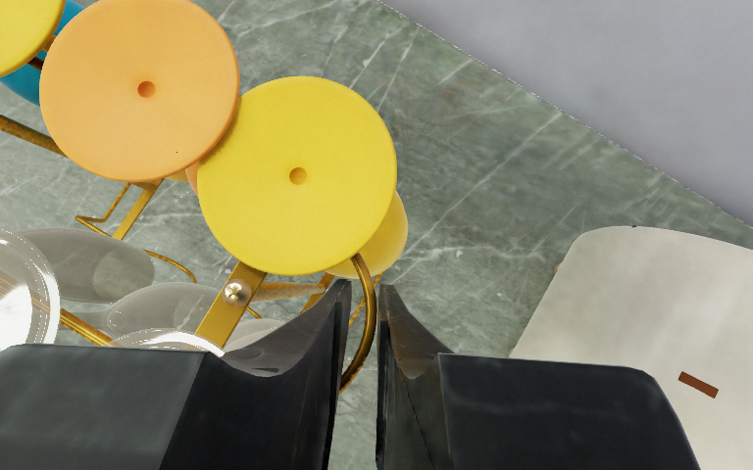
With the gripper as reference, the yellow plastic wine glass seen at (277,214) sits to the left.
The straight-line distance between the gripper tips and the orange plastic wine glass seen at (115,94) is 12.1 centimetres.
The forward distance from the fingertips along the gripper's pointing direction to the yellow plastic wine glass seen at (277,214) is 1.3 centimetres.
